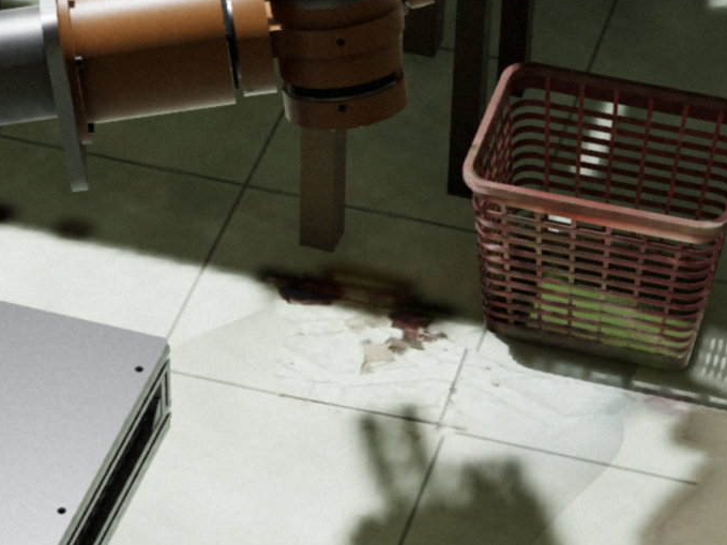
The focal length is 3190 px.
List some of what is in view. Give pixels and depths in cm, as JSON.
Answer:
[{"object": "red basket", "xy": [602, 294], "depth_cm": 415.3}, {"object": "beige scrap", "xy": [374, 359], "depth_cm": 421.6}]

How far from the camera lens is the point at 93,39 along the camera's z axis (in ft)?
9.939

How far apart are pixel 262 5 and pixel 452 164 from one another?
1.427 meters

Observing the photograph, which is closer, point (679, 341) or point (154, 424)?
point (154, 424)

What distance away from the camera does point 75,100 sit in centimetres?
302.4

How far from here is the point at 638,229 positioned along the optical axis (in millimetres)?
4040

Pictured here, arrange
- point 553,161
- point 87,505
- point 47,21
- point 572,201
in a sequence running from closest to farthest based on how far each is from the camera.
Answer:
1. point 47,21
2. point 87,505
3. point 572,201
4. point 553,161

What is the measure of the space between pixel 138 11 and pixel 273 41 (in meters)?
0.133

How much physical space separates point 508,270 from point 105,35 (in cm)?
124.0

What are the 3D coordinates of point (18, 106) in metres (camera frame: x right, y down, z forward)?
(-0.331, -0.159, 3.057)

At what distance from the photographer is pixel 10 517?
3.423 meters

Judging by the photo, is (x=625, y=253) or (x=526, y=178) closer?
(x=625, y=253)

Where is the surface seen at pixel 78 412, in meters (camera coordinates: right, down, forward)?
(-0.317, 0.156, 3.550)

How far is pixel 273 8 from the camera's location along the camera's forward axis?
10.082 feet

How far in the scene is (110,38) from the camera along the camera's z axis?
3.030 m

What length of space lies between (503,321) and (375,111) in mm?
1193

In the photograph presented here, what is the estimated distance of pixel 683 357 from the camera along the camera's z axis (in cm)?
419.9

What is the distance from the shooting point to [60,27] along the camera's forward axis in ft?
9.872
